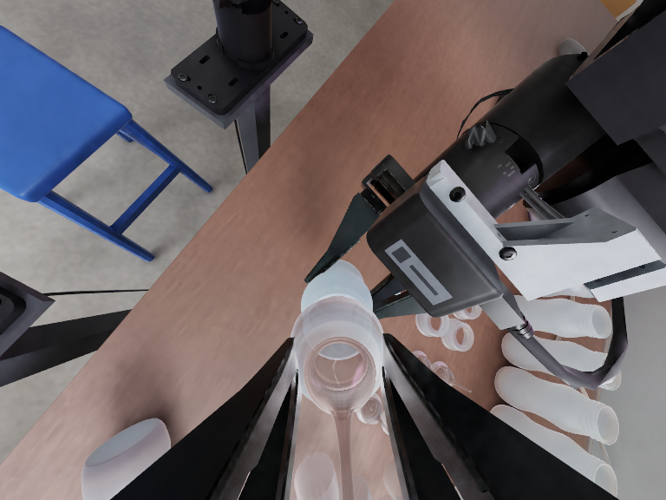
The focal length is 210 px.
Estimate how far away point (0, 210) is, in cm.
74.7
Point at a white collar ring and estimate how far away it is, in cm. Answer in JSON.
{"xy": [449, 341], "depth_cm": 29.6}
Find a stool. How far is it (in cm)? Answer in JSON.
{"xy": [52, 121], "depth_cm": 44.7}
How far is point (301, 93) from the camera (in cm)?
115.2
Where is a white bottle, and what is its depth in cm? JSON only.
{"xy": [588, 423], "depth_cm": 22.9}
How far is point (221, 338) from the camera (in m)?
0.232
